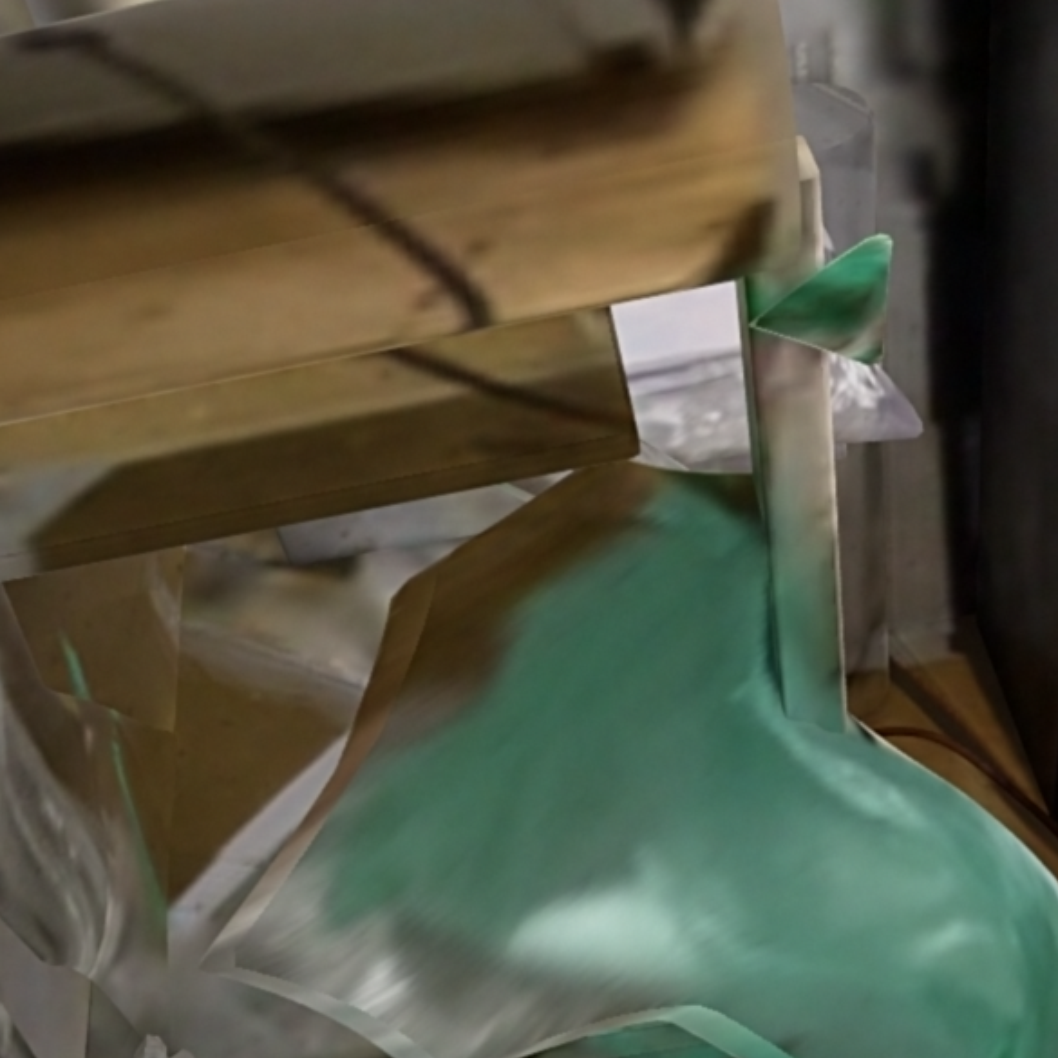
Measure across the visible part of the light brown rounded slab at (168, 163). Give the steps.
Physical span ≈ 10.0 cm
Opposite edges: (133, 5), (217, 383)
Span in pixels = sqrt((217 - 133)^2 + (383 - 5)^2) = 387 px
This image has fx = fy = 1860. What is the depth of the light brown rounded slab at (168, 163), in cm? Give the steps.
Distance = focal length * physical span / span in pixels = 1860 * 10.0 / 387 = 48.1 cm
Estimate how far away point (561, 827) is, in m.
0.636
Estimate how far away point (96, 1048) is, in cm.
86.5
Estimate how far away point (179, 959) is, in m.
0.890
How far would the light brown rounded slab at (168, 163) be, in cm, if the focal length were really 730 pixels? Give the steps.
Distance = focal length * physical span / span in pixels = 730 * 10.0 / 387 = 18.9 cm
